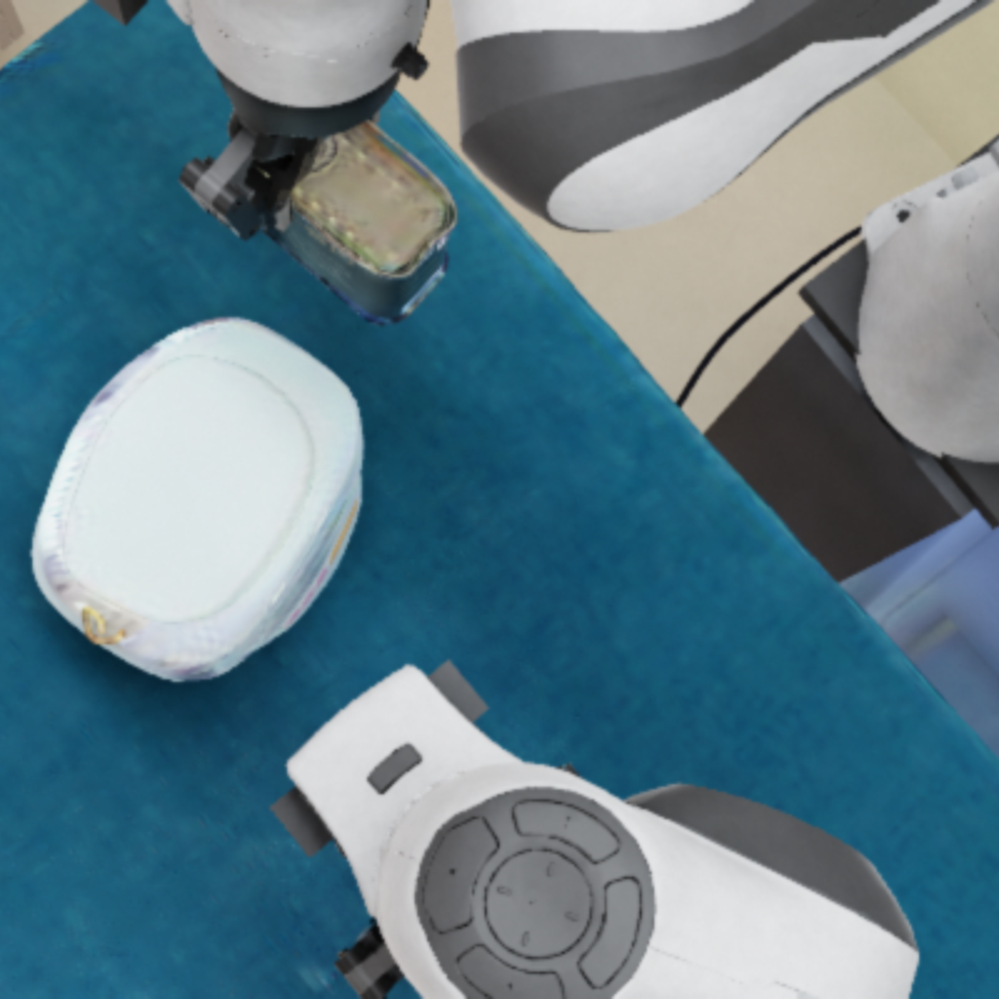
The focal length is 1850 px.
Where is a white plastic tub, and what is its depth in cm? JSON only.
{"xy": [203, 543], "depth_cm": 88.3}
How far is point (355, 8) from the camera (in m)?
0.612
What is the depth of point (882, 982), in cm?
58.9
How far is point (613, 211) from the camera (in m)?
0.570
